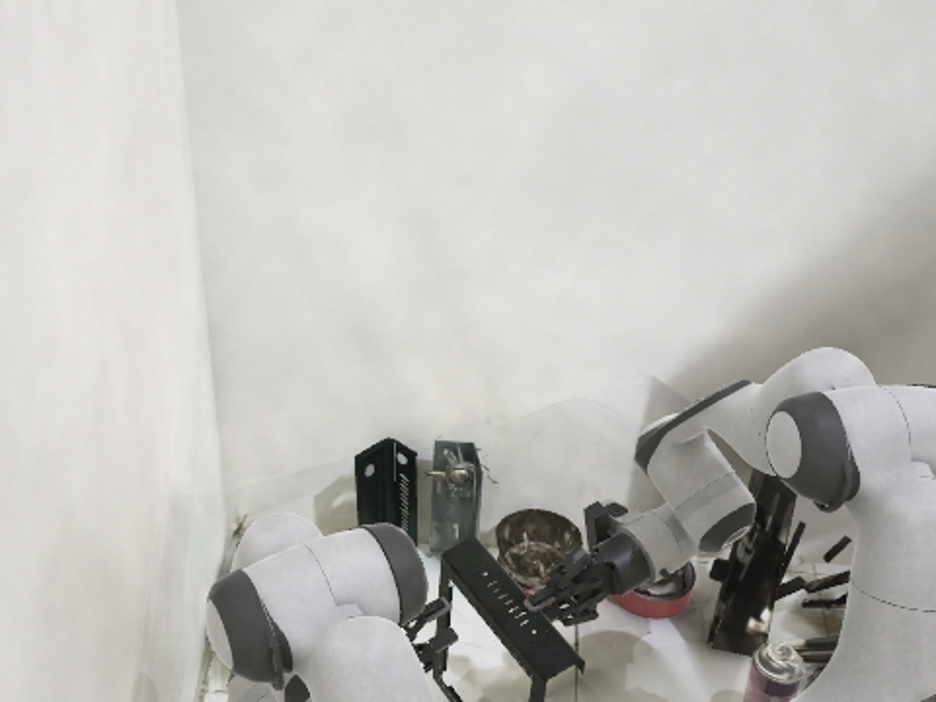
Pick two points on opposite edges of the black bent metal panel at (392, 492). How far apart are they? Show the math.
Actual size ≈ 10.3 cm
Opposite edges: (356, 492), (417, 492)
Size in pixels = 417 - 356 = 61 px
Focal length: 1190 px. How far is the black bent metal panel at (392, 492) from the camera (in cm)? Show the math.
Depth = focal length × actual size / size in pixels = 1190 × 10.3 / 61 = 200.9 cm
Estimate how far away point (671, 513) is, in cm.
163.4
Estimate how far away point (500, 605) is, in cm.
160.8
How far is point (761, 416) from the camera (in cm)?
133.7
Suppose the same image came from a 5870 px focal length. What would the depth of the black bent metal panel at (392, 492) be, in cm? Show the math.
Depth = focal length × actual size / size in pixels = 5870 × 10.3 / 61 = 991.2 cm
